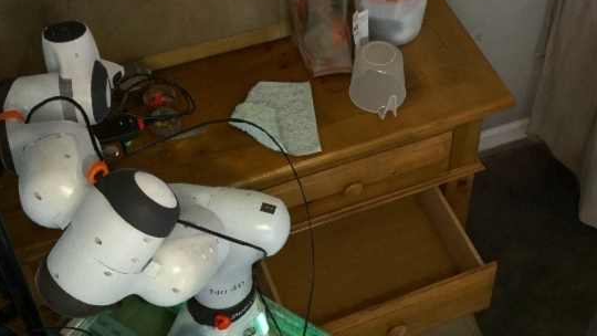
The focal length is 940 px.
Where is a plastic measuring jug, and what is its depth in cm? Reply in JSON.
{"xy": [376, 70], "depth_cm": 205.9}
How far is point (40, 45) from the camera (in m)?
2.01
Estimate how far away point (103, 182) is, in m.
1.22
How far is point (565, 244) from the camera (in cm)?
296.7
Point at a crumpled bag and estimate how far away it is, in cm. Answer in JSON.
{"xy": [314, 35], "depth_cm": 210.8}
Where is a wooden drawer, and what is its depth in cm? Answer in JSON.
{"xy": [353, 186], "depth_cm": 219.4}
